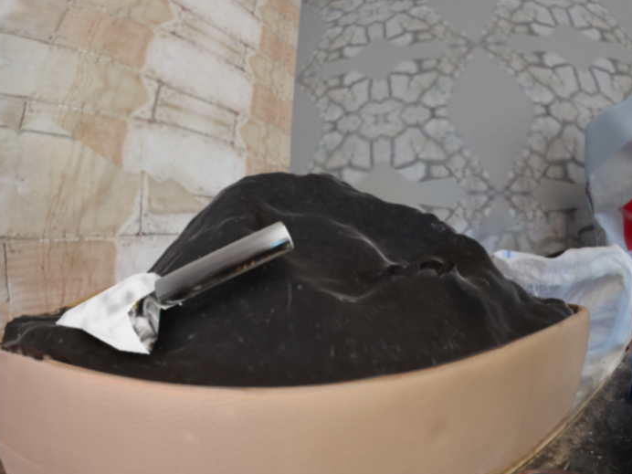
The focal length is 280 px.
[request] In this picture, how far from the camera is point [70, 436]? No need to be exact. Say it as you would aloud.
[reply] seven centimetres
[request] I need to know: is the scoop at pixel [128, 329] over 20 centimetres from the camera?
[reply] nope
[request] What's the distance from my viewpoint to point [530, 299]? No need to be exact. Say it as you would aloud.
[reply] twenty-three centimetres
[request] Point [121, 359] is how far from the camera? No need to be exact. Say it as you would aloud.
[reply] eleven centimetres
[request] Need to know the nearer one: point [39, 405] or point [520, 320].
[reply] point [39, 405]
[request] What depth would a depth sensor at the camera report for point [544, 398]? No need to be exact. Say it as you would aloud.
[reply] fifteen centimetres
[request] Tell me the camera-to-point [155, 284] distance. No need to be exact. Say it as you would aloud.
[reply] thirteen centimetres
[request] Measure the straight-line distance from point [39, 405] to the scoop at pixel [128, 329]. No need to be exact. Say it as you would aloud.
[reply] seven centimetres
